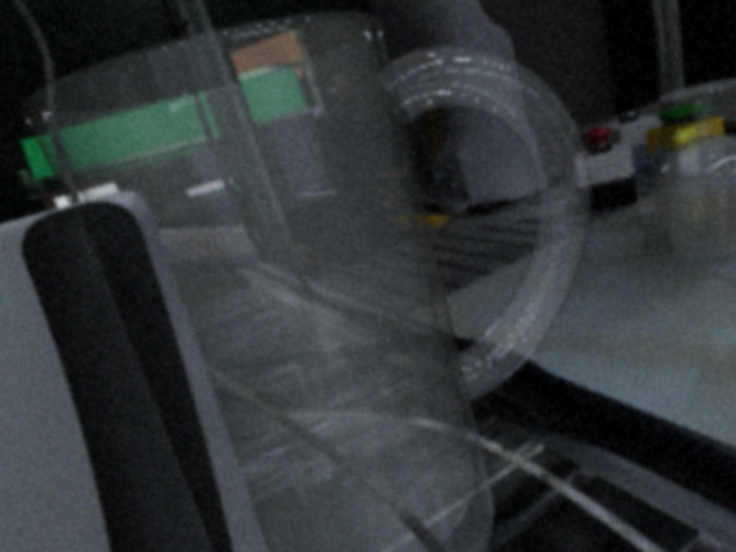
Q: Looking at this photo, is the surface at x=642, y=272 farther from the camera than the surface at x=16, y=254? True or false?
A: true
Q: Tell me if the surface at x=725, y=324 is nearer to the camera than 500 mm. True or false?
A: true
Q: How far back from the lens is the surface at x=620, y=203?
A: approximately 664 mm
Q: For the surface at x=173, y=438 and the surface at x=84, y=357, whose distance to the camera is larger?
A: the surface at x=173, y=438
Q: Where along the depth axis is the surface at x=126, y=521, counting from the camera?
A: approximately 17 mm
Q: Please estimate how far the surface at x=84, y=357 lies from the surface at x=173, y=438.
A: approximately 35 mm
Q: I need the actual distance from the surface at x=126, y=521 to the surface at x=642, y=272, not the on-screen one.
A: approximately 505 mm
